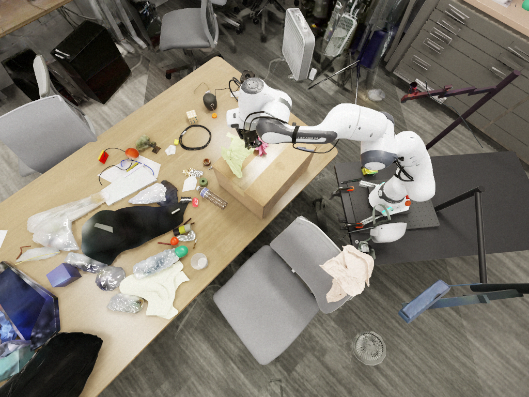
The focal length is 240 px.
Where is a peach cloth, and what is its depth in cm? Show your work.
Location: (353, 269)
Edges: (331, 275), (373, 266)
Apparent size = sqrt((373 - 331)^2 + (275 - 266)^2) = 43 px
Actual size: about 18.3 cm
Distance from the camera = focal length * actual size / apparent size = 240 * 18.3 / 43 = 102.1 cm
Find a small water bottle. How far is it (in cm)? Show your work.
Location: (215, 201)
Edges: (198, 188), (226, 206)
Apparent size = sqrt((226 - 198)^2 + (206 - 188)^2) = 33 px
Actual size: about 20.3 cm
Distance from the camera = focal length * actual size / apparent size = 240 * 20.3 / 33 = 147.6 cm
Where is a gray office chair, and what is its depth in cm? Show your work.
Location: (258, 296)
Edges: (256, 251), (310, 321)
Apparent size = sqrt((310 - 256)^2 + (321 - 251)^2) = 88 px
Actual size: about 51.5 cm
Distance from the camera = focal length * actual size / apparent size = 240 * 51.5 / 88 = 140.5 cm
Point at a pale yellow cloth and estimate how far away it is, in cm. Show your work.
Location: (160, 290)
Edges: (151, 275), (164, 317)
Apparent size = sqrt((164 - 151)^2 + (317 - 275)^2) = 44 px
Actual size: about 22.9 cm
Distance from the camera = focal length * actual size / apparent size = 240 * 22.9 / 44 = 124.9 cm
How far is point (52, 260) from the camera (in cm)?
134.3
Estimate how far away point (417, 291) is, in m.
2.010
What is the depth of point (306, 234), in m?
1.110
